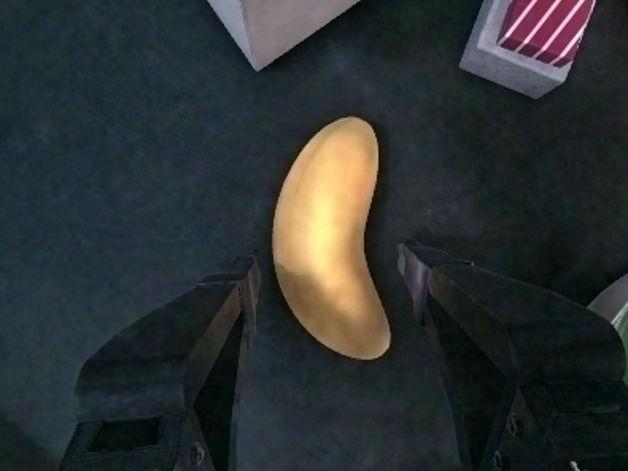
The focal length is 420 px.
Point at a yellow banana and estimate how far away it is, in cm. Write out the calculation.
Position in the image: (328, 244)
Edge pixels: (320, 130), (335, 351)
Apparent size = √((335 - 320)² + (351 - 130)²) = 222 px
Actual size ≈ 7.8 cm
Depth = focal length × actual size / apparent size = 420 × 7.8 / 222 = 14.8 cm
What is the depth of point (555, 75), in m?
0.154
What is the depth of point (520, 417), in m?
0.076
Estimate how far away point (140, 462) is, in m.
0.068
